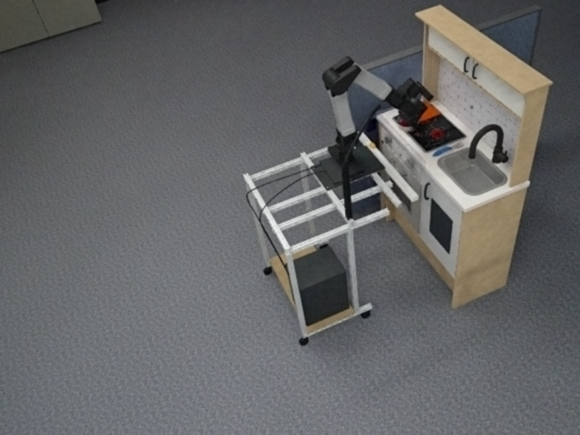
**Question:** How far is the white door at <436, 234> from me, looking through this camera? A rough figure will do.
**Answer:** In camera coordinates, the white door at <436, 234> has a depth of 8 feet.

**Question:** Along the viewing direction, how far away is pixel <217, 421>? A rough figure will do.
**Answer:** Measured from the camera, pixel <217, 421> is 8 feet away.

**Question:** Could you estimate how far pixel <227, 373> is from the camera? A rough figure will do.
**Answer:** By my estimate, pixel <227, 373> is 8 feet from the camera.

**Question:** Please report the distance between the lens and pixel <381, 272>. A rough figure will do.
**Answer:** Pixel <381, 272> is at a depth of 9 feet.

**Question:** What depth does the camera see pixel <340, 131> at? A rough figure will do.
**Answer:** The camera's distance to pixel <340, 131> comes out to 7 feet.

**Question:** camera to pixel <323, 204> distance pls
A rough figure will do.
**Answer:** The depth at pixel <323, 204> is 10 feet.

**Question:** I need to know: is pixel <206, 306> nearer the camera than pixel <419, 415> is? (yes/no)
**Answer:** no

